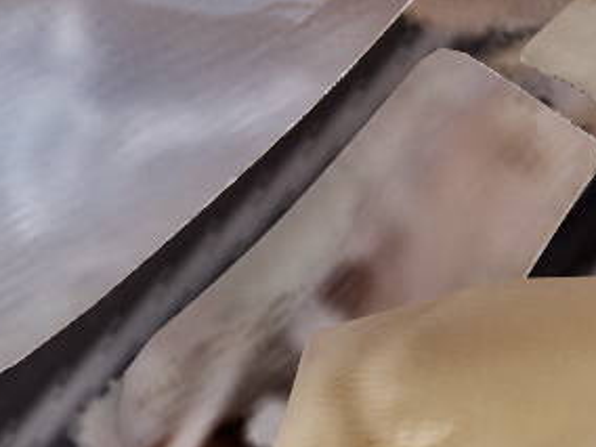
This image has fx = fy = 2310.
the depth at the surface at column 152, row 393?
roughly 39.8 centimetres
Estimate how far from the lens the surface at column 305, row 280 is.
roughly 38.7 centimetres
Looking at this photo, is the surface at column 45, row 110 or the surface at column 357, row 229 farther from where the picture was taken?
the surface at column 357, row 229
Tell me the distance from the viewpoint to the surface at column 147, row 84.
roughly 31.7 centimetres
